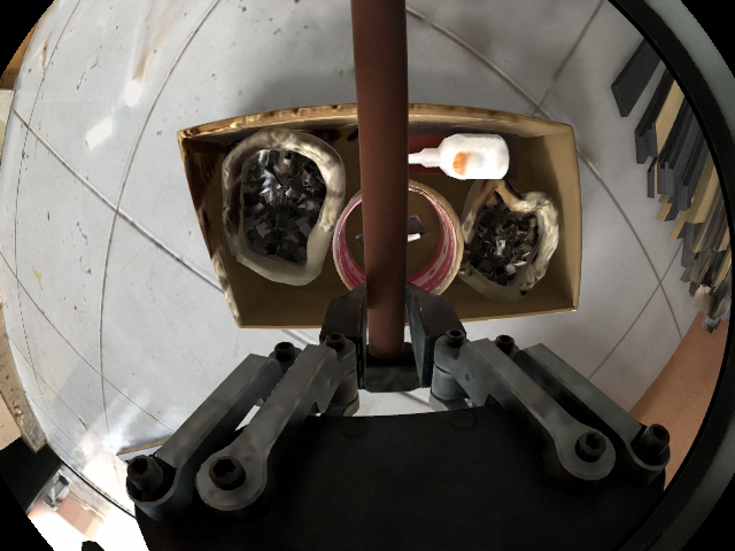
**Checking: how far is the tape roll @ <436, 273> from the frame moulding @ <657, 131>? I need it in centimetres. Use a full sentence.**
Taking depth into account, the tape roll @ <436, 273> and the frame moulding @ <657, 131> are 29.1 cm apart.

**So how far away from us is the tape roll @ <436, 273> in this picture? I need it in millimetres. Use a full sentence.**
The range from the camera to the tape roll @ <436, 273> is 204 mm.

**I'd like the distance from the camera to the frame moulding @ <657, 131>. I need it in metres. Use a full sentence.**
From the lens, the frame moulding @ <657, 131> is about 0.158 m away.

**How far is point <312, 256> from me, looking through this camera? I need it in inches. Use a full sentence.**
Point <312, 256> appears at a camera distance of 7.4 in.

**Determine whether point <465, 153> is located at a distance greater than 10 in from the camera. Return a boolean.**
false

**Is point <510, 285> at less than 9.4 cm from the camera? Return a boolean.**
false

